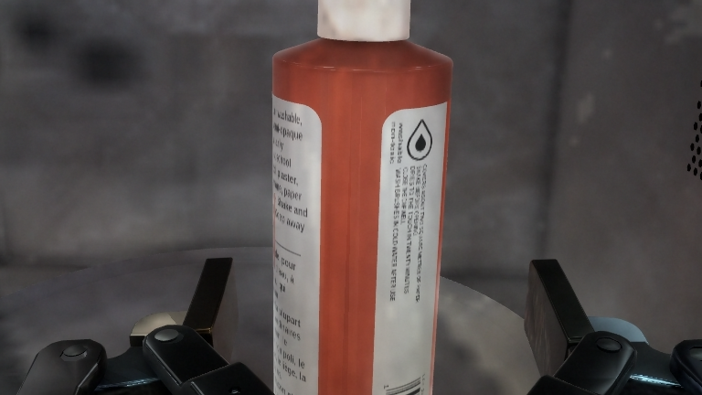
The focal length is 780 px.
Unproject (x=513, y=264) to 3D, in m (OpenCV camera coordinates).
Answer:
(0.093, 0.038, 0.447)

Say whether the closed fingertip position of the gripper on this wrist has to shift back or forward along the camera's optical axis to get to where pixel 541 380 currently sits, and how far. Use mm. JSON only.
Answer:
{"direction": "back", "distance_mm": 72}

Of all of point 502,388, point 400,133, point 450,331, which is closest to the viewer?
point 400,133

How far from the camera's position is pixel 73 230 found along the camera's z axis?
0.443 m

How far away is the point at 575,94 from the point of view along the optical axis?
0.387 metres

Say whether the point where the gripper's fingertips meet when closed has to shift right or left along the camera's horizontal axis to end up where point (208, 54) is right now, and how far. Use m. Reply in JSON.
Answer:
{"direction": "left", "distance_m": 0.084}

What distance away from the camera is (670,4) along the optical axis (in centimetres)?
27.3

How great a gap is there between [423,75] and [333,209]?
43 mm

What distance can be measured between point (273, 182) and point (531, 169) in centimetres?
23.7

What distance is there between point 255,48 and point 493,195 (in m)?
0.153

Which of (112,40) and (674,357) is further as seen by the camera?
(112,40)

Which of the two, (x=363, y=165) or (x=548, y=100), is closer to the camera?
(x=363, y=165)

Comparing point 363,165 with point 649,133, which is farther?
point 649,133

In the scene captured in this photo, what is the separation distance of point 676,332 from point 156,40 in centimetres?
28.9

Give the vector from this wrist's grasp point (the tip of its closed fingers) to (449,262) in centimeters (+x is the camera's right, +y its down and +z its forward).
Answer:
(4.8, 1.6, 22.7)

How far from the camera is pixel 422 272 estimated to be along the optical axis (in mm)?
223

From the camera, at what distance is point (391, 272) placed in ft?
0.710

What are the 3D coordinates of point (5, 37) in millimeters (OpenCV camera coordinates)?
(-182, -85, 412)

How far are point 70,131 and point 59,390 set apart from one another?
0.303 m

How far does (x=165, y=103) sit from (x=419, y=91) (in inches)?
9.76

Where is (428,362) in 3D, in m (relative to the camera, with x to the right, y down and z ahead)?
(0.023, 0.050, 0.238)

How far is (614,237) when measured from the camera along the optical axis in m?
0.324

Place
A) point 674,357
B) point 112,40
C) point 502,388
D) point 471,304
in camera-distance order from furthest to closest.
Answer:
point 112,40, point 471,304, point 502,388, point 674,357

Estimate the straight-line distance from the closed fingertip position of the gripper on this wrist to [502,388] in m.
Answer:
0.119

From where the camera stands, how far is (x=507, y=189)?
43.4 cm

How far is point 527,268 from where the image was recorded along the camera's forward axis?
447 mm

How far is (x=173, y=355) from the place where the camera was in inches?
6.30
